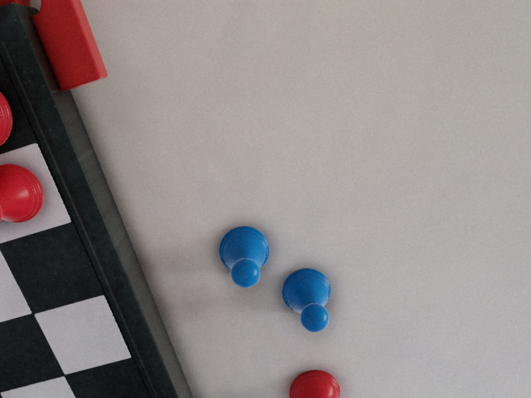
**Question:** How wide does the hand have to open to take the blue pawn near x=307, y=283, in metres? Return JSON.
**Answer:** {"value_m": 0.014}

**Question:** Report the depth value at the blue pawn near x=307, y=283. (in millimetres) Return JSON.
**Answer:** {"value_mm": 148}

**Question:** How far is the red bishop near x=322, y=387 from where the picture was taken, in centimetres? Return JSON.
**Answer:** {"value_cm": 16.2}

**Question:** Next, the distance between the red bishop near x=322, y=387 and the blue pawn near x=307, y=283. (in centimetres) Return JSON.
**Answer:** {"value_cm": 3.8}

